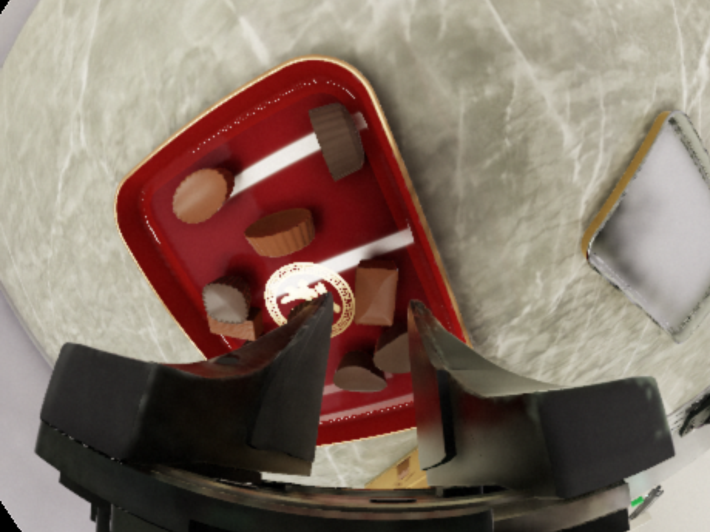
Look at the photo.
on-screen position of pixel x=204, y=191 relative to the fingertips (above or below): Above.
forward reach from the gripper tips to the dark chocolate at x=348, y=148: 0.040 metres.
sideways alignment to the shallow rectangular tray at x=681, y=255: 0.239 metres right.
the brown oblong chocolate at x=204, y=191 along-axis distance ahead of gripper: 0.037 metres.
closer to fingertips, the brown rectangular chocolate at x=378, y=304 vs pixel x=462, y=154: The brown rectangular chocolate at x=378, y=304.
